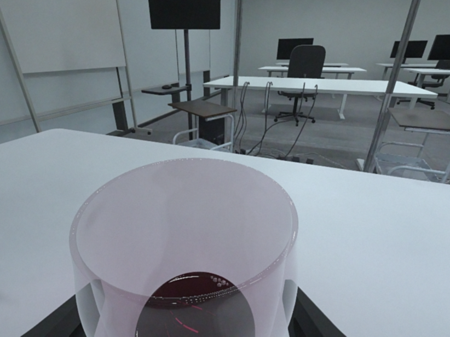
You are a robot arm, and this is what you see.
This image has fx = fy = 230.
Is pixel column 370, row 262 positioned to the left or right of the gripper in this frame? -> Right
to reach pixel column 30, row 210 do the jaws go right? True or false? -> False
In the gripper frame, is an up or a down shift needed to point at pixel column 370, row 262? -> Down
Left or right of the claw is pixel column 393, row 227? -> Right
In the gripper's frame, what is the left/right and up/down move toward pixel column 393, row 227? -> Right: 11.1 inches, then down: 4.9 inches
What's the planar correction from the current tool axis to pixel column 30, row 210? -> Left: 11.8 inches, then down: 4.9 inches
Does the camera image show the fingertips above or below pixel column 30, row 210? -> Below
